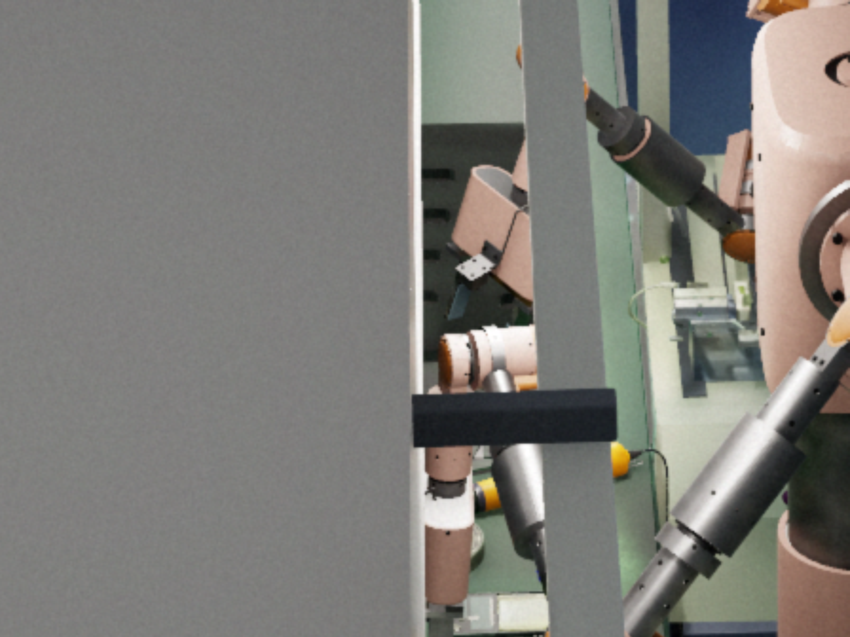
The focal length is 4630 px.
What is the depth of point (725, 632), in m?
4.981
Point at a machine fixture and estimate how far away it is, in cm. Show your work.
Location: (735, 345)
Edge pixels: (691, 282), (700, 380)
Apparent span = √((700 − 691)² + (380 − 282)²) = 98 px
Physical span ≈ 10.7 cm
Depth = focal length × physical span ÷ apparent span = 4630 × 10.7 ÷ 98 = 505.5 cm
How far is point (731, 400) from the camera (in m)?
4.937
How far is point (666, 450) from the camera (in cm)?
493.3
